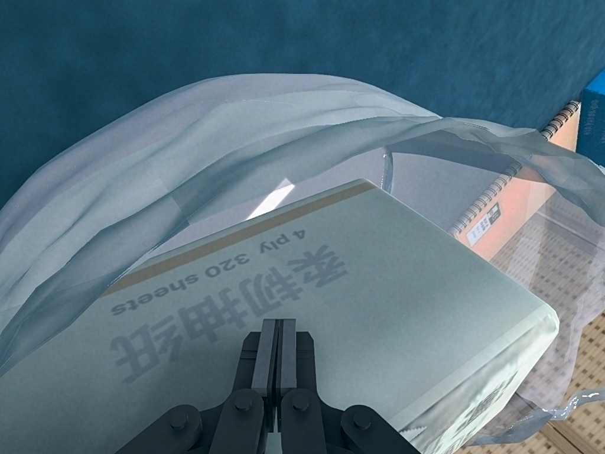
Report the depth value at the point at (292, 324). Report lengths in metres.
0.147 metres
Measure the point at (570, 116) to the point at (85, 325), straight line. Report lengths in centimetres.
51.8 centimetres
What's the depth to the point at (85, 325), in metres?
0.184 metres
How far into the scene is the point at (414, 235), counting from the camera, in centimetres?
23.7 centimetres
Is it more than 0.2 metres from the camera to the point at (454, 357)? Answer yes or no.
No
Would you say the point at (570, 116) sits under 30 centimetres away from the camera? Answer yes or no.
No
